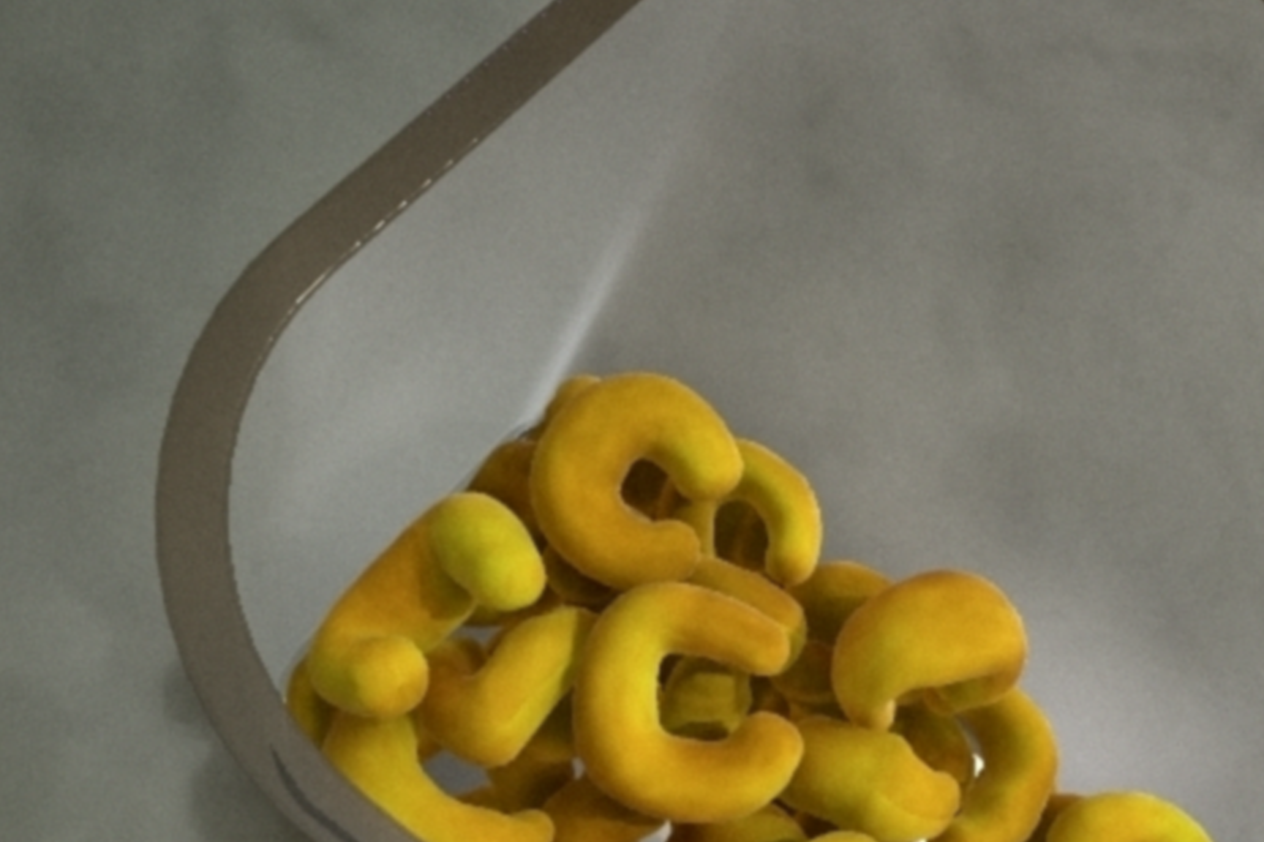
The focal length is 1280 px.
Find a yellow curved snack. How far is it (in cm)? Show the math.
Pixel: (905, 649)
Edges: (830, 668), (1021, 622)
Size in pixels = √((1021 − 830)² + (668 − 622)²) = 196 px
Real size ≈ 3.0 cm
Distance = focal length × real size / size in pixels = 1280 × 3.0 / 196 = 19.6 cm
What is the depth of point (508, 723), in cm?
18.2
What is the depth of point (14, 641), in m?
0.197
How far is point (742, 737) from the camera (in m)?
0.189
